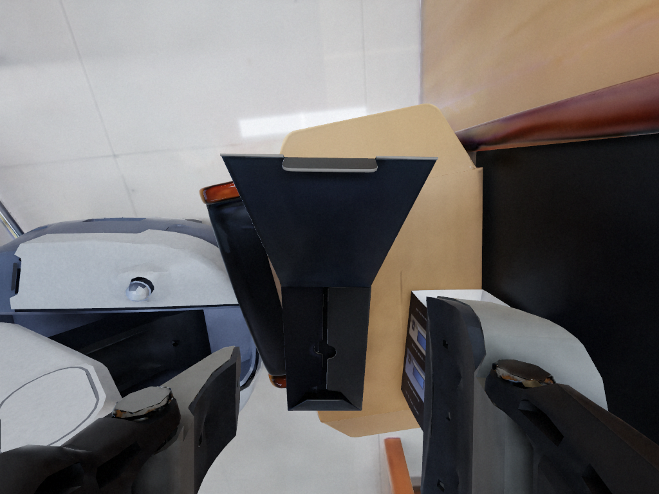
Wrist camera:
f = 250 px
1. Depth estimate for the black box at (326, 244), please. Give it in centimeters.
18.2 cm
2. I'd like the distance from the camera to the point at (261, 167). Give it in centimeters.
11.5 cm
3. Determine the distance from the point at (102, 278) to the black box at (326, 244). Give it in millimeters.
598 mm
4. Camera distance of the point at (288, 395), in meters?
0.316 m
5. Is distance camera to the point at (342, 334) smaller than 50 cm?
Yes
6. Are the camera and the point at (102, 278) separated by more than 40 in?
No
